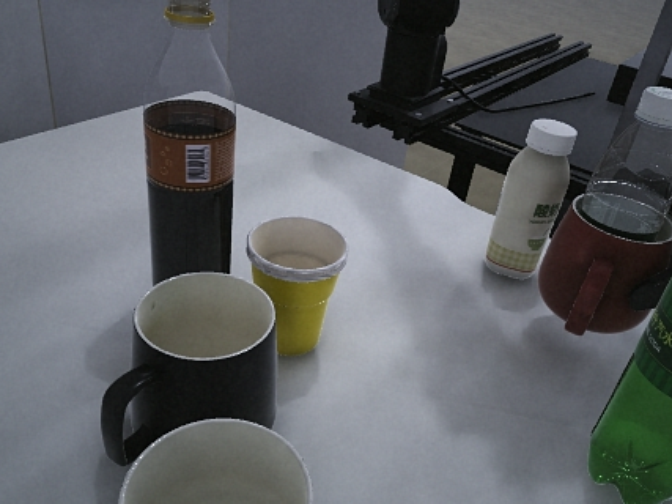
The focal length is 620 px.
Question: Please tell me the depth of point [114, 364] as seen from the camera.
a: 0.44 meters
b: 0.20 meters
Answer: a

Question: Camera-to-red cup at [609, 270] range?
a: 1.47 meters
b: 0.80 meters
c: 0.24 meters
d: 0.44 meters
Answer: d

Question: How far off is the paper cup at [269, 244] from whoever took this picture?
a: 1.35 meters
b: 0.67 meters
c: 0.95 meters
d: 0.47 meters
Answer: d

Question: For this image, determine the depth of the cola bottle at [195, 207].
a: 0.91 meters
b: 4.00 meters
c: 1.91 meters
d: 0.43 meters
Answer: d

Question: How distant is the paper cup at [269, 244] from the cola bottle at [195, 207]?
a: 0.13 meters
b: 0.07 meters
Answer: b

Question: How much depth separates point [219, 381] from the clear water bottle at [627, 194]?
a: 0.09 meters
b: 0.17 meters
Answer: a

